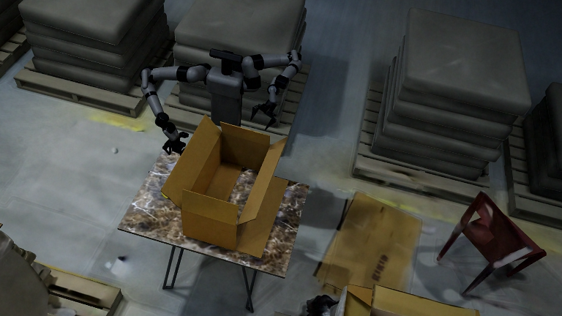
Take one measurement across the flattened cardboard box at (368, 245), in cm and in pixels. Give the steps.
Real size: about 55.0 cm
Edges: (339, 237), (412, 259)
Size in pixels = sqrt((412 - 339)^2 + (259 - 237)^2) = 76 px
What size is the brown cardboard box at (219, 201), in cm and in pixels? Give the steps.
Real size: about 63.4 cm
Edges: (207, 242), (242, 128)
Size in pixels = sqrt((242 - 207)^2 + (242 - 128)^2) = 119 px
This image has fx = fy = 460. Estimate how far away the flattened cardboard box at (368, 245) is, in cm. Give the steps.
Distance = focal length * real size / size in pixels = 460 * 55.0 / 76 = 332.9 cm
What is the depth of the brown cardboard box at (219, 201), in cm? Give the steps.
Distance = focal length * real size / size in pixels = 460 * 63.4 / 119 = 245.1 cm
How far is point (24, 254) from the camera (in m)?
2.525
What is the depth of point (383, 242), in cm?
340.9
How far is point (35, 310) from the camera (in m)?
2.601
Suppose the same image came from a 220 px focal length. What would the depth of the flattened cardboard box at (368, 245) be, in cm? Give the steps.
Distance = focal length * real size / size in pixels = 220 * 55.0 / 76 = 159.2 cm
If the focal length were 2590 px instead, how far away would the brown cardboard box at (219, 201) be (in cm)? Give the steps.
Distance = focal length * real size / size in pixels = 2590 * 63.4 / 119 = 1379.9 cm
